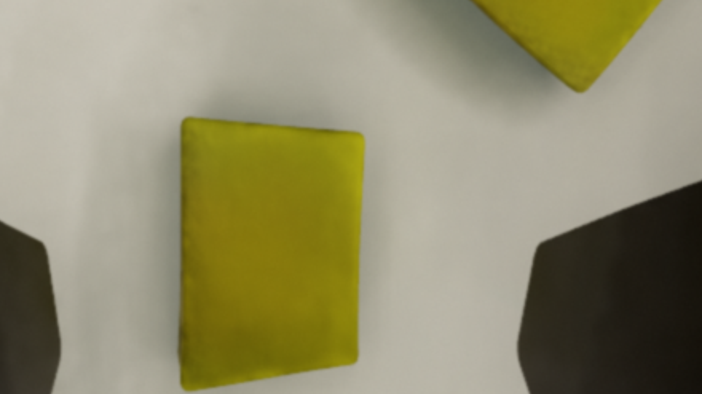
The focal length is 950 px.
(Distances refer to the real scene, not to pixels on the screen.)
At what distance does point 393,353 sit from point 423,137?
0.097 feet

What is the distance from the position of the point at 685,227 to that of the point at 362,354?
8.3 centimetres

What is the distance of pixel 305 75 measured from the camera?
125 millimetres

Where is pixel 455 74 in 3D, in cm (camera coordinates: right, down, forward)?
(1.4, -1.6, 12.8)

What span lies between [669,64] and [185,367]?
7.5 centimetres

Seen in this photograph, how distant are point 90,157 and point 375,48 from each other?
0.040m

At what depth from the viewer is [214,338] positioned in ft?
0.357

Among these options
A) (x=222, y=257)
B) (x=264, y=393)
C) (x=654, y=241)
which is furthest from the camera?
(x=264, y=393)

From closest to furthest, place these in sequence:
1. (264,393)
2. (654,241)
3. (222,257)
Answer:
(654,241) < (222,257) < (264,393)

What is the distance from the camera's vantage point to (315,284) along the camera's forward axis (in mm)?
109

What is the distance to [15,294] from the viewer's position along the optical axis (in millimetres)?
64

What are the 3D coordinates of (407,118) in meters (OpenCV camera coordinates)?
(0.007, -0.010, 0.127)

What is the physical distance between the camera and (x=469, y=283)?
5.15 inches

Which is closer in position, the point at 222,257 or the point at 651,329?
the point at 651,329

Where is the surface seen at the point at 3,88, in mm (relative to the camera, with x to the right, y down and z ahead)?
(-41, -13, 109)

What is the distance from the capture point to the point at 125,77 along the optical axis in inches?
4.70

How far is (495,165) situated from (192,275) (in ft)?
0.148

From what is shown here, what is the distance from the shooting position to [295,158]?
0.355ft

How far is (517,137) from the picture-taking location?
129 mm

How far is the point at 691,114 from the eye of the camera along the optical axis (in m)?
0.132

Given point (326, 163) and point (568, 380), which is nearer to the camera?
point (568, 380)

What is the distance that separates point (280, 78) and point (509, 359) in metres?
0.050

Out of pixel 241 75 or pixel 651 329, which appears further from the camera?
pixel 241 75
